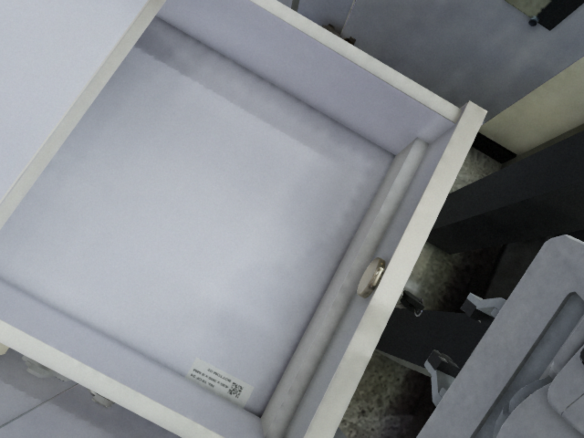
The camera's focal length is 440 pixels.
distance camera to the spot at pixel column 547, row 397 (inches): 8.0
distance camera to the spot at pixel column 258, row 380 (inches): 19.8
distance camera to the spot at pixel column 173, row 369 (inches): 19.4
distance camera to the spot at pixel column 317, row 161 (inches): 21.9
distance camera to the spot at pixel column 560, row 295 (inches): 9.7
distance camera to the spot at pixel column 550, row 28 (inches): 37.2
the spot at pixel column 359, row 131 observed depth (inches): 22.2
